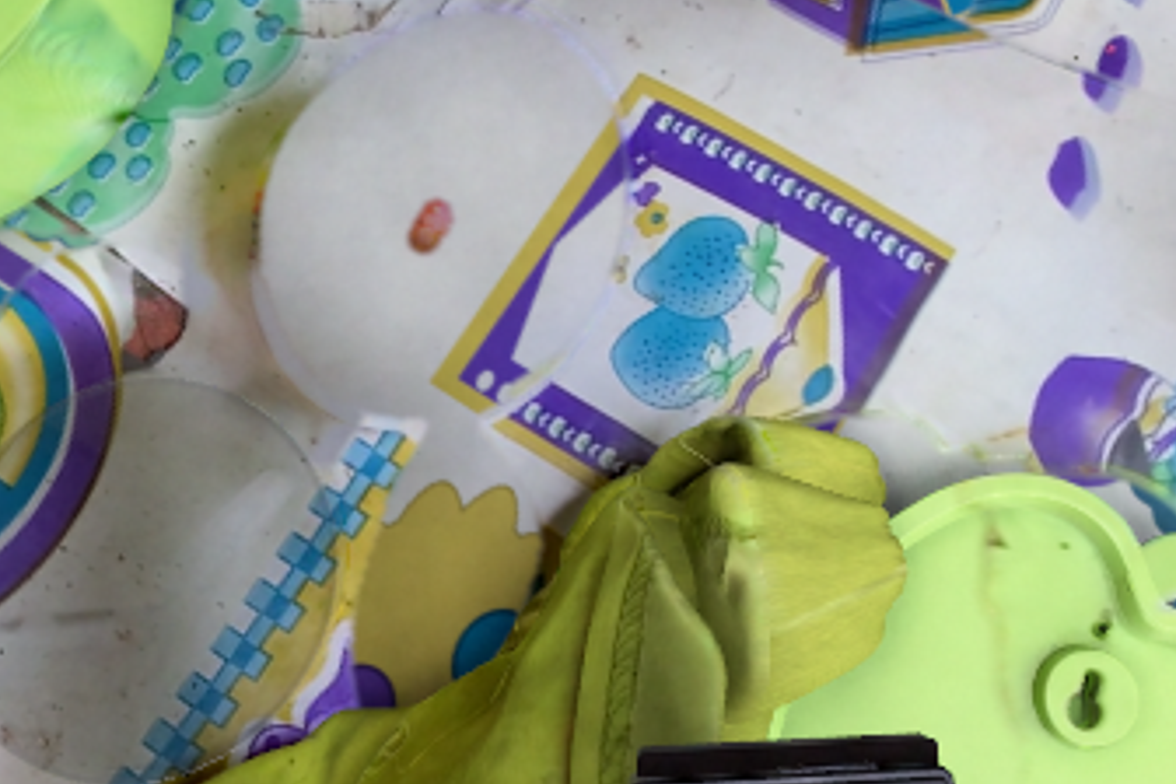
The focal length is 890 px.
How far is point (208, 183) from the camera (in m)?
0.288
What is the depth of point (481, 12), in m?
0.292
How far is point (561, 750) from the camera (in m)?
0.191
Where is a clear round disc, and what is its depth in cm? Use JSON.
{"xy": [92, 551], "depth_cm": 26.9}
